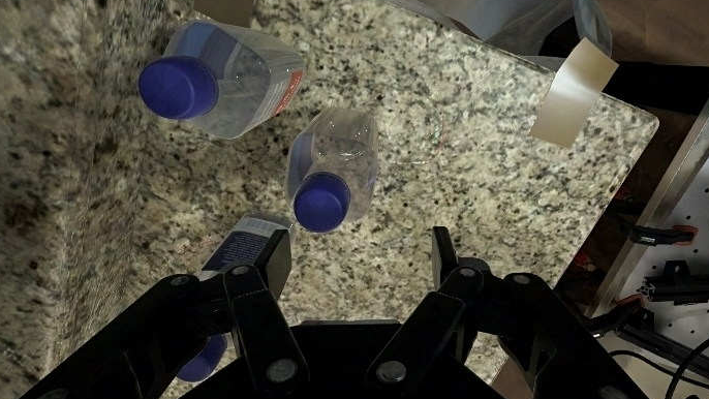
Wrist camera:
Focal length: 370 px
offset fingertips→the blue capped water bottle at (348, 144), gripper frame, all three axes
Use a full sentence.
For the jaws to reach the blue capped water bottle at (348, 144), they need to travel 0.5 in left, 1.5 in up and 2.5 in forward.
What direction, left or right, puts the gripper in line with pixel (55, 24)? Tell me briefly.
Measured against the claw, pixel (55, 24) lies left.
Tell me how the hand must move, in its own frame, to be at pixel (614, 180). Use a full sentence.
It's 10.1 in right, 1.1 in down and 8.1 in forward in the gripper's frame.
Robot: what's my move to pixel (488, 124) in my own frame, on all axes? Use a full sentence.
Seen from the gripper's frame, the fingertips reach pixel (488, 124) by moving 4.5 in right, 1.2 in up and 7.9 in forward.
